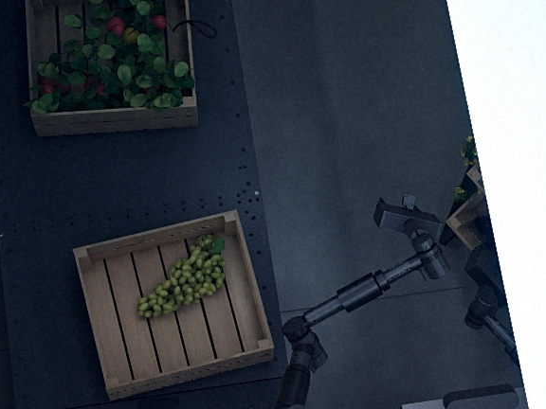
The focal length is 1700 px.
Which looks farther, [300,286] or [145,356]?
[300,286]

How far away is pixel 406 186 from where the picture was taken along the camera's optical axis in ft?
16.779

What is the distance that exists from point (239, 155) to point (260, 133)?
0.535 m

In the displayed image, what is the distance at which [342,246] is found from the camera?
5.050 m

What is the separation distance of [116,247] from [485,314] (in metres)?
0.978

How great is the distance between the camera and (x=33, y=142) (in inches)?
181.90

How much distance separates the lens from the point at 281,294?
499.8 centimetres

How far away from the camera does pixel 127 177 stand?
4.597 m

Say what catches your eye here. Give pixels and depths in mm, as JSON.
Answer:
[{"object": "strawberries", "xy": [103, 91], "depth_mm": 4479}]

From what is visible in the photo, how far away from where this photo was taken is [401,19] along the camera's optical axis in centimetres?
528.6

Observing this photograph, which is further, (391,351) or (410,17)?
(410,17)

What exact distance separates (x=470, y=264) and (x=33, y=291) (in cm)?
114.8

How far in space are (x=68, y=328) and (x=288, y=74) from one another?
119.9 cm

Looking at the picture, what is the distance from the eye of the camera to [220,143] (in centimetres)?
463.6

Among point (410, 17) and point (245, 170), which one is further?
point (410, 17)

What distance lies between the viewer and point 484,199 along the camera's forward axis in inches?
183.89

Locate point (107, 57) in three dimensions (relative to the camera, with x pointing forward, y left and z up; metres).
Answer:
(4.509, 0.438, 0.390)

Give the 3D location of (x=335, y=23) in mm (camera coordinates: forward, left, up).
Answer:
(5275, -193, 563)
